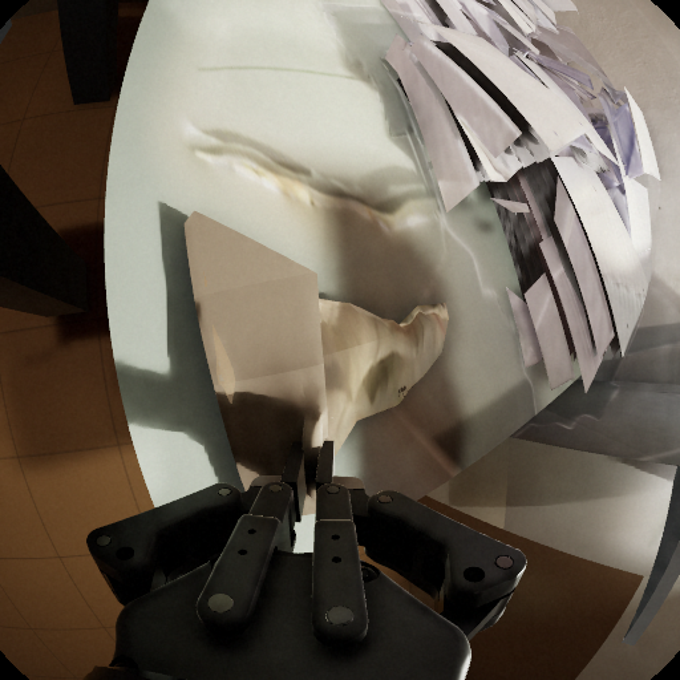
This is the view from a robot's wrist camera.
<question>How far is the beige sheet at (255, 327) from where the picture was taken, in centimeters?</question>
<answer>About 15.0 cm.</answer>
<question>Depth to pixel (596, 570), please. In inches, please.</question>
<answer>It's 18.7 in away.</answer>
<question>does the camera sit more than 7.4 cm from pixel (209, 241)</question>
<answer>Yes.</answer>
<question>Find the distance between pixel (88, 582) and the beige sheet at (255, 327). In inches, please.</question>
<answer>About 46.8 in apart.</answer>
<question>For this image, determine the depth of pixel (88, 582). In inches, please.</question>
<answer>Roughly 22.7 in.</answer>
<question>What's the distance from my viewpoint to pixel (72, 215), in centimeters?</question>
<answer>About 62.0 cm from the camera.</answer>
